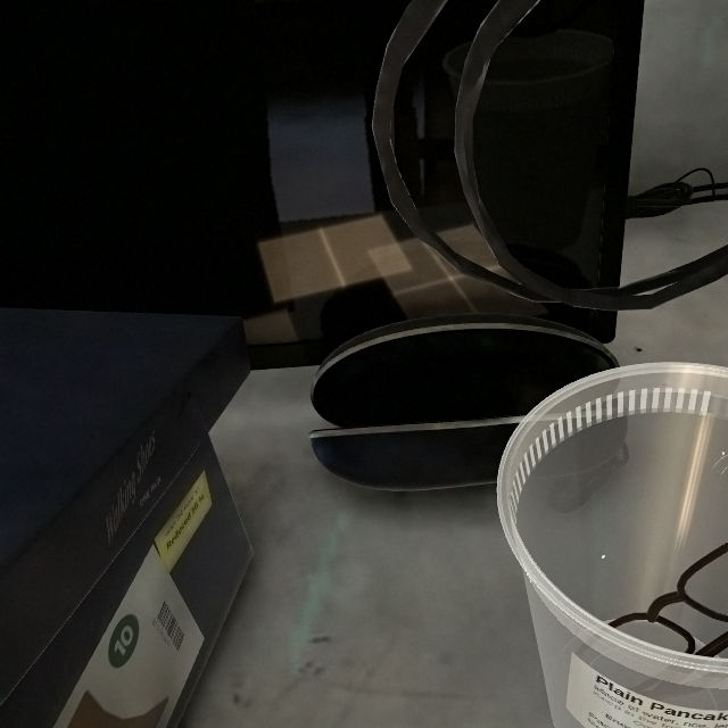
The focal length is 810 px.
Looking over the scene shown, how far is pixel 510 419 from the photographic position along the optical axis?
1.245 ft

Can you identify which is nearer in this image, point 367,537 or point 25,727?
point 25,727

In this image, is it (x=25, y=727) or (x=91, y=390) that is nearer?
(x=25, y=727)

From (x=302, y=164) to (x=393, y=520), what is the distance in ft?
0.609

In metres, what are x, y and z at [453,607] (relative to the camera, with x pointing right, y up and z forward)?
(0.042, -0.114, 0.377)

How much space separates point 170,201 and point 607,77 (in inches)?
8.52

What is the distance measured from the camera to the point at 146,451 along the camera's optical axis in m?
0.294

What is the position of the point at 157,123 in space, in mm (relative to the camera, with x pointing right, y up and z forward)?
(-97, 113, 381)

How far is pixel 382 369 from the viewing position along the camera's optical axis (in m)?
0.455

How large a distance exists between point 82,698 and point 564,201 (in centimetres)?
30.2

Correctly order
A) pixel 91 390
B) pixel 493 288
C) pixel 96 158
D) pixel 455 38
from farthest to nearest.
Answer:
pixel 493 288
pixel 96 158
pixel 455 38
pixel 91 390

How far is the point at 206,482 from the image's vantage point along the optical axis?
0.348 metres

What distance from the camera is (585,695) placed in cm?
25.4

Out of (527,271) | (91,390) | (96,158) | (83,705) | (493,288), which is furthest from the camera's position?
(493,288)

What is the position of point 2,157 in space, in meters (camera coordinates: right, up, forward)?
(-0.176, 0.101, 0.394)

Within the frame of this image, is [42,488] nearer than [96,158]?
Yes

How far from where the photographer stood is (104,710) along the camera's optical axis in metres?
0.292

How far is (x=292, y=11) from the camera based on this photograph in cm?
34.7

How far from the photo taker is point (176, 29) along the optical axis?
353 mm

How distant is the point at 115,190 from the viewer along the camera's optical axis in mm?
404

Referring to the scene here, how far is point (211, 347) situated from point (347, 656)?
15.2 centimetres

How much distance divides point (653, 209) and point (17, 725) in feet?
1.717

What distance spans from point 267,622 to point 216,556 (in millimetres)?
45
